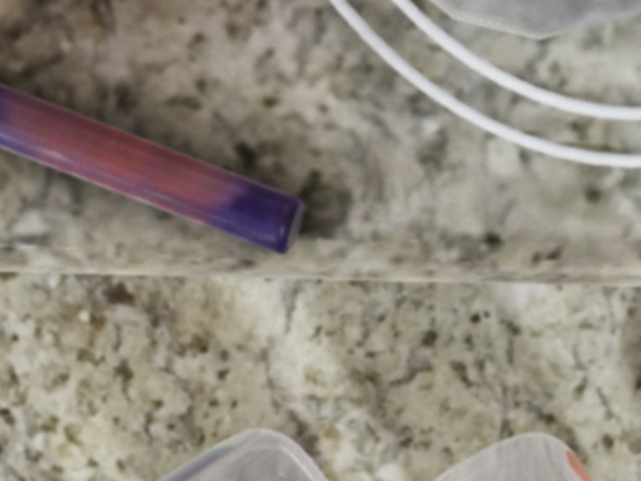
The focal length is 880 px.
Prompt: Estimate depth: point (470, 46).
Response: About 20.4cm.

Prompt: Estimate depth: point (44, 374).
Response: About 35.1cm.

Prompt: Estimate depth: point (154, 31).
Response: About 22.0cm.

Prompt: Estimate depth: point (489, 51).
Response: About 20.3cm.

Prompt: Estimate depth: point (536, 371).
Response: About 31.2cm.

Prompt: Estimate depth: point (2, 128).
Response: About 21.4cm.

